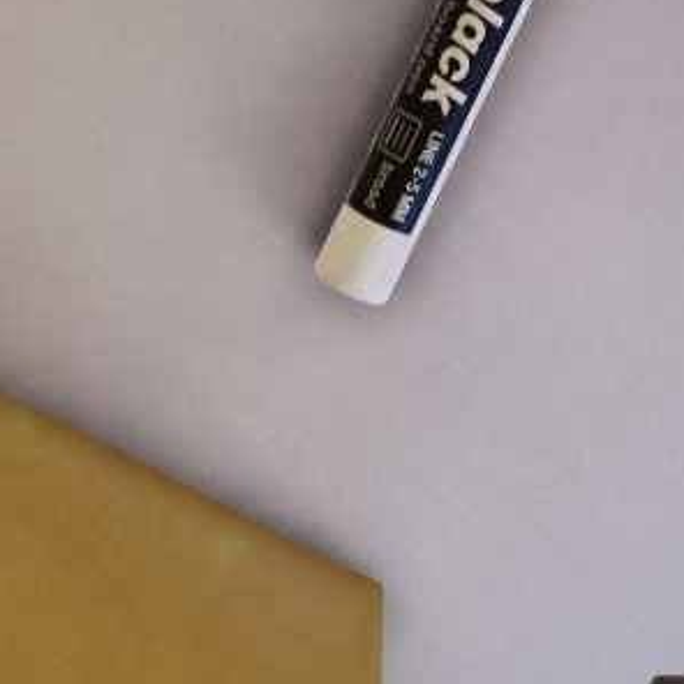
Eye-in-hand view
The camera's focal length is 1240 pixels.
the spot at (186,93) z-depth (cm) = 28
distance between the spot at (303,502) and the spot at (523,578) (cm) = 6
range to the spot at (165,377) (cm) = 31
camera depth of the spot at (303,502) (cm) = 32
